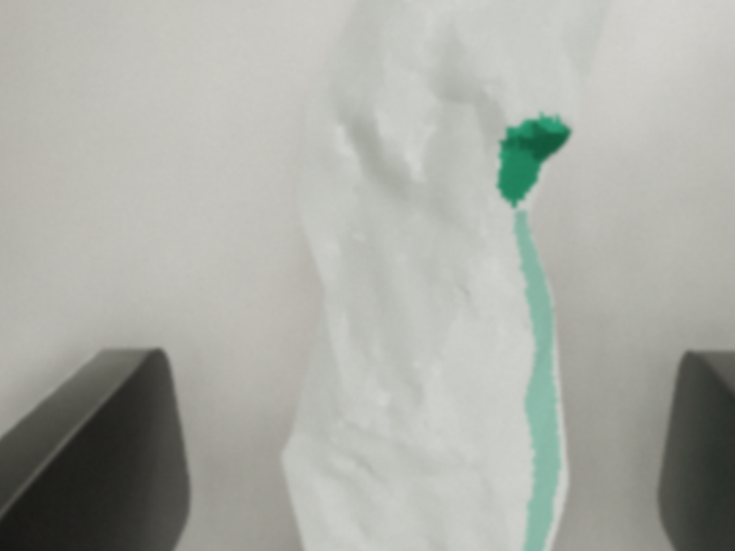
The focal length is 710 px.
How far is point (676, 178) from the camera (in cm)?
8.5
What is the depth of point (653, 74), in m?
0.080
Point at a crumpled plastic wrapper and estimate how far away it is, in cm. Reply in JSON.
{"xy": [460, 339], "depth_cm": 6.7}
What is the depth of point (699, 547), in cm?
7.1
